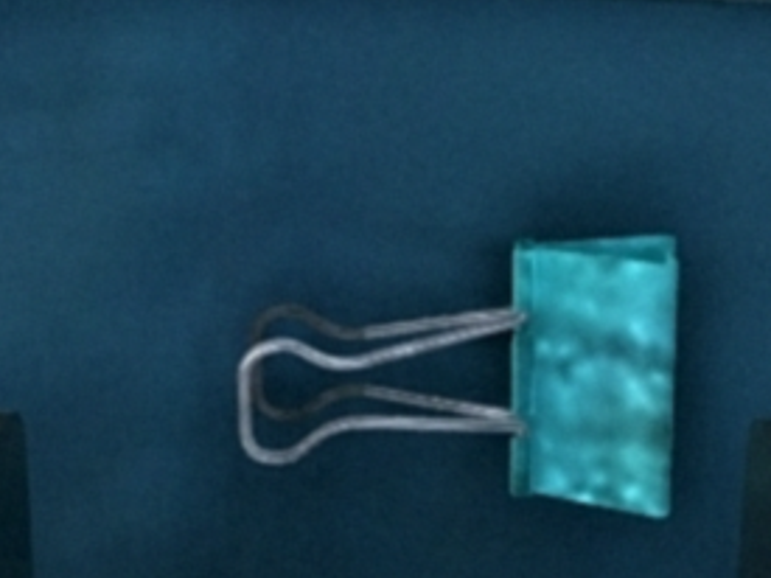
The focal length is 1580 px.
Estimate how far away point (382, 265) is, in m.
0.20
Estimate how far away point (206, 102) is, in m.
0.19
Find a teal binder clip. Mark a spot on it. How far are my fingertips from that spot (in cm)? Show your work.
Where the fingertips would meet: at (388, 507), depth ≈ 15.1 cm
Teal binder clip: at (564, 377), depth ≈ 19.2 cm
Forward = object depth - fingertip depth = 19.2 - 15.1 = 4.1 cm
Right of the fingertips ≈ 2.0 cm
Down from the fingertips ≈ -0.9 cm
Distance = √(forward² + right² + down²) = √(4.1² + 2.0² + (-0.9)²) = 4.6 cm
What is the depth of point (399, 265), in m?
0.20
